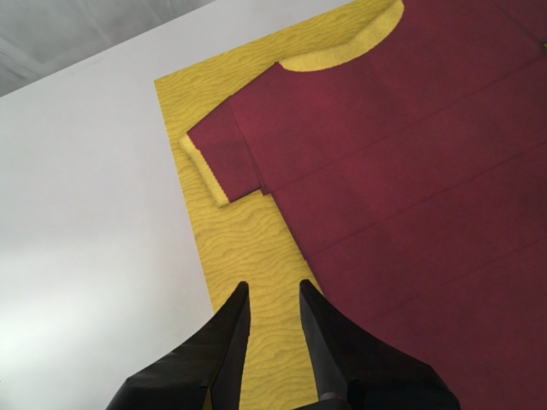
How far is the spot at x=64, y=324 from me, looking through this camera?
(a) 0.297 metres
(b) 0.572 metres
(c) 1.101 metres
a
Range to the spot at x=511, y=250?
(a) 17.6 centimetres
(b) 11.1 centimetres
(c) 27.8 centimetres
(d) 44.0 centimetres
a
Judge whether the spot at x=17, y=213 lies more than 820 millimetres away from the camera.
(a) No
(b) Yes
a
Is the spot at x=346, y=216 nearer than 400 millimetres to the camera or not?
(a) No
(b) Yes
b
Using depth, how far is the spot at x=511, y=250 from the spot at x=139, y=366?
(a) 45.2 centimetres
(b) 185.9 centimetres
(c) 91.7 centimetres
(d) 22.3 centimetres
a
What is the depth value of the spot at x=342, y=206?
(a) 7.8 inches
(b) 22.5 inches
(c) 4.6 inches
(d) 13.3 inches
a
